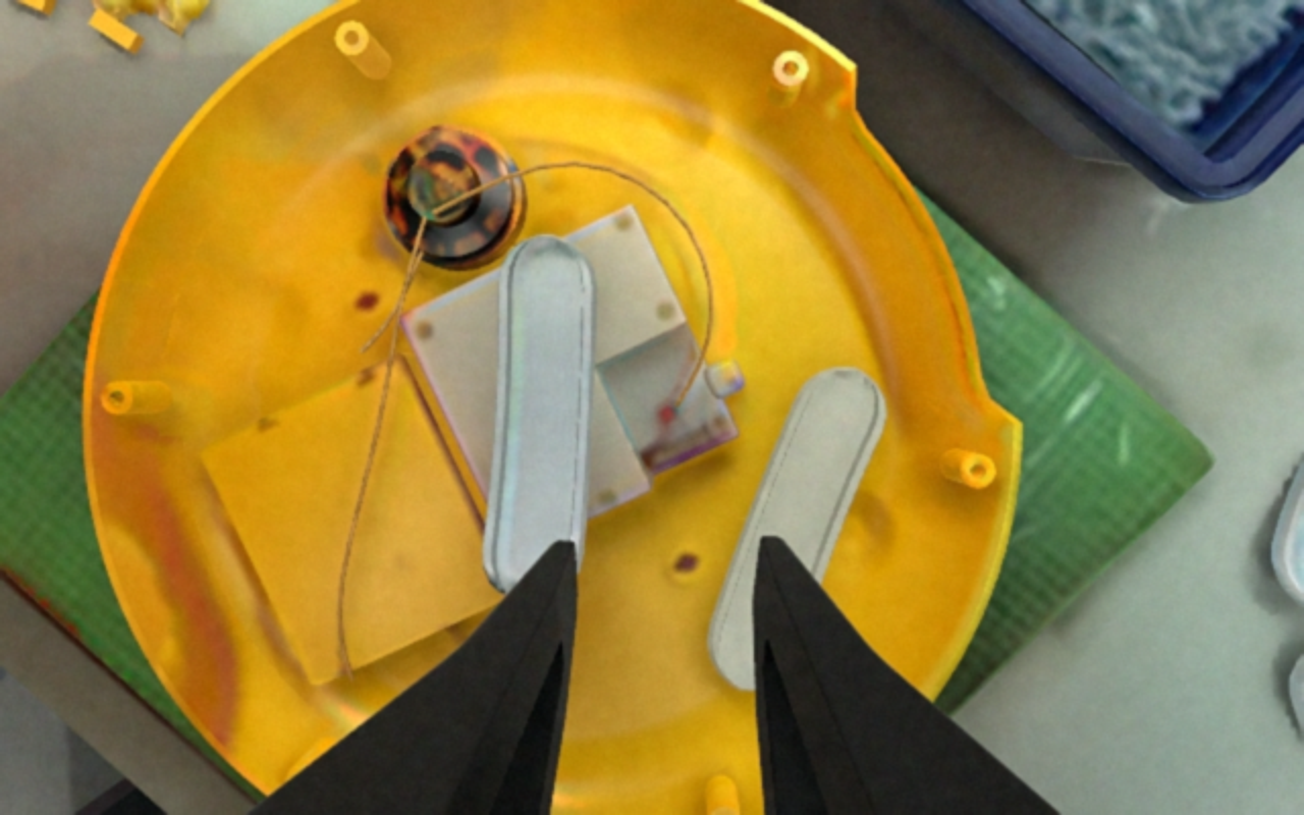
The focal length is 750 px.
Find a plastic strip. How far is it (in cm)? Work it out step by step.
Position in the image: (534, 422)
Edge pixels: (495, 413), (592, 419)
Span in pixels = sqrt((592 - 495)^2 + (419 - 413)^2) = 97 px
True span ≈ 2.0 cm
Distance from the camera = focal length * true span / span in pixels = 750 * 2.0 / 97 = 15.5 cm
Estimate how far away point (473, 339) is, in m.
0.158
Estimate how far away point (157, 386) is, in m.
0.161
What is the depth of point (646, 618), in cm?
17.6
